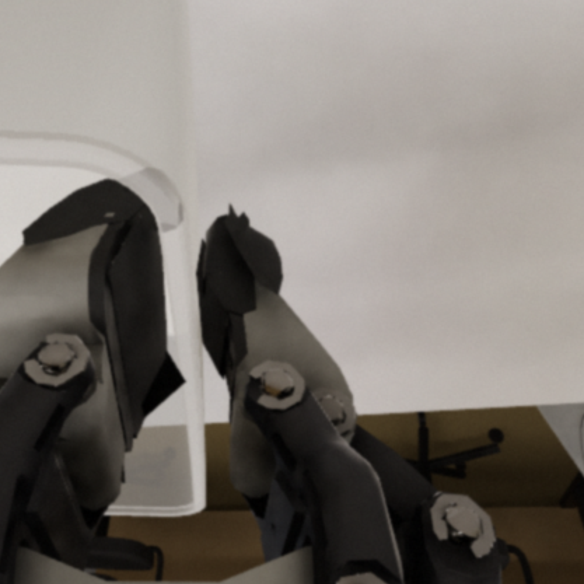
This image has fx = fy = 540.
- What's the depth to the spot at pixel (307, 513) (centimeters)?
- roughly 7.1 cm
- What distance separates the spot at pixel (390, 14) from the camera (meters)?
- roughly 0.146 m
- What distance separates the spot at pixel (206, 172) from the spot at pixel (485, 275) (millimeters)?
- roughly 130 mm
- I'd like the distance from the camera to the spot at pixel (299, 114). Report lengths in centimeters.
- roughly 17.2 cm
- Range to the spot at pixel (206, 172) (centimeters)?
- roughly 19.1 cm
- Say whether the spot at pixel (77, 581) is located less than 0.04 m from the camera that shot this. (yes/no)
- no
